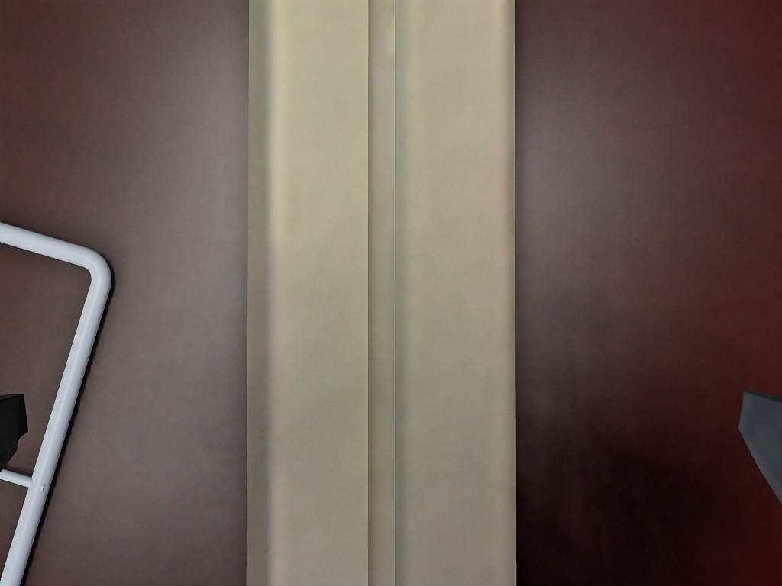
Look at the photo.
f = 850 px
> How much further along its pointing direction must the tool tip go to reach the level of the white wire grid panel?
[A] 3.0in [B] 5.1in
[A] 3.0in
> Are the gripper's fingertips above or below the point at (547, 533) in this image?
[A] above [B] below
[A] above
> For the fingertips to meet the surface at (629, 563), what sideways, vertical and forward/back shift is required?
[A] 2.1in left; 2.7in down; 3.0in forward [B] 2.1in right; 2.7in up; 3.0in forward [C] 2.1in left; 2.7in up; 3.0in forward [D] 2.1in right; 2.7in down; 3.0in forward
[D] 2.1in right; 2.7in down; 3.0in forward
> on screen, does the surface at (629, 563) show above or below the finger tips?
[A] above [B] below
[B] below
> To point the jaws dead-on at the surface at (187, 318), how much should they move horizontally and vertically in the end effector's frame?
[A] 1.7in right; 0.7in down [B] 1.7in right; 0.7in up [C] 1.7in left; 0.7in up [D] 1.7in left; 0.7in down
[D] 1.7in left; 0.7in down
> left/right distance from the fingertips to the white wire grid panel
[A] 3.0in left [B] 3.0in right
[A] 3.0in left
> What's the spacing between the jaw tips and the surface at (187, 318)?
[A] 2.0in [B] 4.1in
[B] 4.1in
